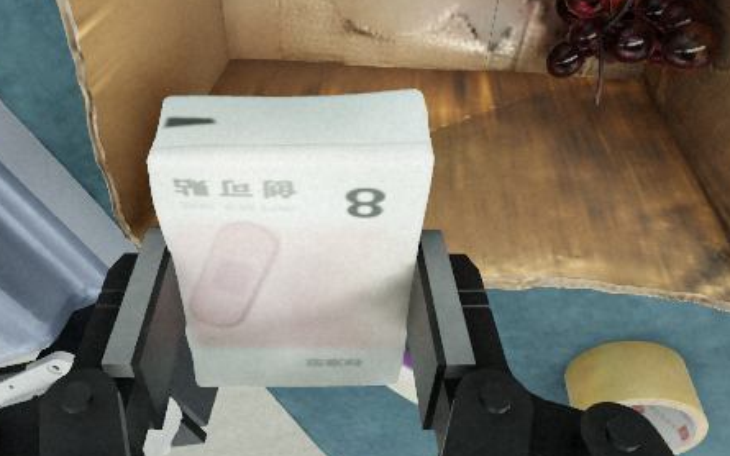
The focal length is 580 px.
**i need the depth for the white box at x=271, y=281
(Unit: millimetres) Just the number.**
123

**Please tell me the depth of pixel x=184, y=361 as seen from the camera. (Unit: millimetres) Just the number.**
619

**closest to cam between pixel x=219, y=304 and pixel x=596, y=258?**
pixel x=219, y=304

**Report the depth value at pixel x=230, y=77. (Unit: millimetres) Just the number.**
308

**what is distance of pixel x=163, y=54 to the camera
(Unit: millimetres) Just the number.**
228

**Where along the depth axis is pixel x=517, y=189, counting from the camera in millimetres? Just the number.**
241

